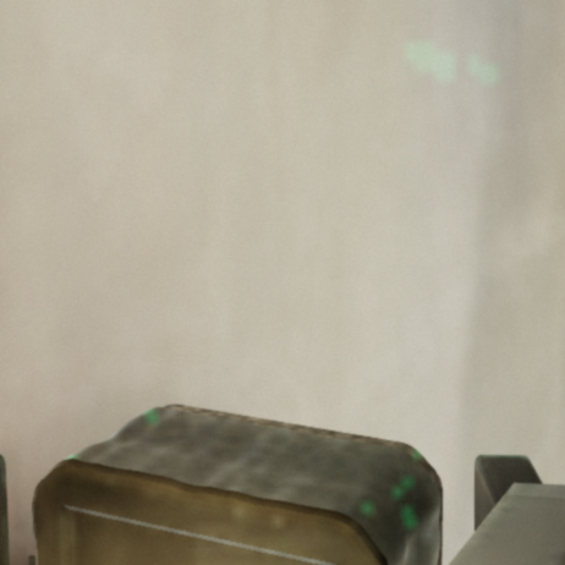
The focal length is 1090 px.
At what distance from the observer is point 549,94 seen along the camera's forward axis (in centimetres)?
68.9

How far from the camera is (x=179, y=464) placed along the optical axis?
5.80 inches

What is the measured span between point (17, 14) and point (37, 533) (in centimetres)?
8.2

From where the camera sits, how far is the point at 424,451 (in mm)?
445

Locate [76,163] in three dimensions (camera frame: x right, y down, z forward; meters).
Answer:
(-0.037, -0.022, 0.196)

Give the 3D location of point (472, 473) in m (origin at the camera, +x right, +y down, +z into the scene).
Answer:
(0.093, 0.093, 0.535)

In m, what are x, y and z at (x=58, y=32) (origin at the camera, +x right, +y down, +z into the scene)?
(-0.039, -0.043, 0.187)

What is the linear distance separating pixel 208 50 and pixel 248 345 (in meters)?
0.075

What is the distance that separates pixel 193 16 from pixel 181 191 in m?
0.038

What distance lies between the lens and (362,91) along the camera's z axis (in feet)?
1.116

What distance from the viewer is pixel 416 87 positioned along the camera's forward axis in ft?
1.303

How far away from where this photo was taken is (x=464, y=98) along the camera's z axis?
46.9 cm

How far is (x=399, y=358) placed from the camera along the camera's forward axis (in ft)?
1.314

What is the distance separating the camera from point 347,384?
348 millimetres

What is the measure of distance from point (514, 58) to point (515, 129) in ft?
0.130

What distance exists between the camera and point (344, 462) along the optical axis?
0.489ft
